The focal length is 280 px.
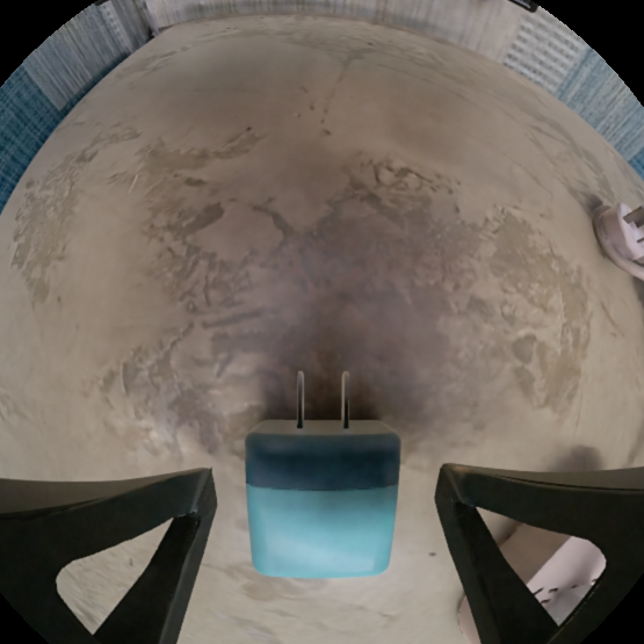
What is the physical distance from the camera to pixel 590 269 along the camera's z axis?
0.101 metres

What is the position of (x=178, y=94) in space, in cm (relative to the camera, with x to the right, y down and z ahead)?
(-9.0, -14.9, 12.0)

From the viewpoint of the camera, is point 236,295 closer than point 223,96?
Yes

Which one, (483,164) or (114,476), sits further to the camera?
(483,164)

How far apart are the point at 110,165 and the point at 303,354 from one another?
6.08 inches

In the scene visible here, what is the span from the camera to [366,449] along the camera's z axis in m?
0.061

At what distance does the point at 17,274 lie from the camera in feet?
0.320

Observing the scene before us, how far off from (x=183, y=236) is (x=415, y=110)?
0.134m

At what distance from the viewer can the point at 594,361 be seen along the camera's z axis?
0.301ft

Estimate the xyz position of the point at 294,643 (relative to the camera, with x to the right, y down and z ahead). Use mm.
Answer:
(-12, 150, 65)

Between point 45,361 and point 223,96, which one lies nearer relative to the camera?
point 45,361

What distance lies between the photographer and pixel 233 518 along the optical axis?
8.0 centimetres

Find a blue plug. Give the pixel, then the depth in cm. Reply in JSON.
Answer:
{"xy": [316, 508], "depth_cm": 5.8}

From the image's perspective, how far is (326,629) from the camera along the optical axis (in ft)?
0.223

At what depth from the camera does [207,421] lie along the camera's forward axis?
0.086m

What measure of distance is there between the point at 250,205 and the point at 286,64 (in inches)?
4.86

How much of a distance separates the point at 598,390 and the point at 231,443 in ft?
0.570

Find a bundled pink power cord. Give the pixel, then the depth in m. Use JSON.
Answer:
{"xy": [606, 221], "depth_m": 0.094}

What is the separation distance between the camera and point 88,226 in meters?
0.101
